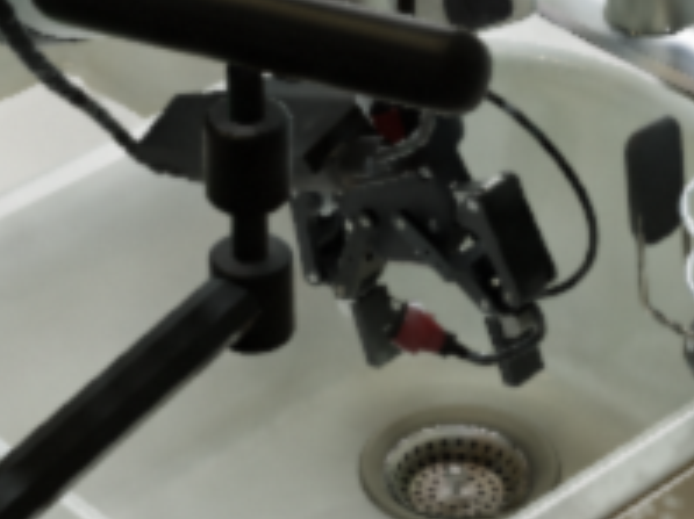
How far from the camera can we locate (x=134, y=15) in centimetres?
106.9

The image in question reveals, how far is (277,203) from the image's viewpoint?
3.574 ft

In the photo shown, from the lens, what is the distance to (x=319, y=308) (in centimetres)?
169.6

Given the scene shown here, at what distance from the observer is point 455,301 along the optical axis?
5.660ft

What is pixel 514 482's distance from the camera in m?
1.681

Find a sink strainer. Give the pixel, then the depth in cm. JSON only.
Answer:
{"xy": [483, 489], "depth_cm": 168.0}

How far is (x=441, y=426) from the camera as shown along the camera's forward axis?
1707mm

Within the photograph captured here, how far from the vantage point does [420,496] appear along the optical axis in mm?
1676

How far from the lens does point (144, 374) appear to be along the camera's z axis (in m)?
1.066
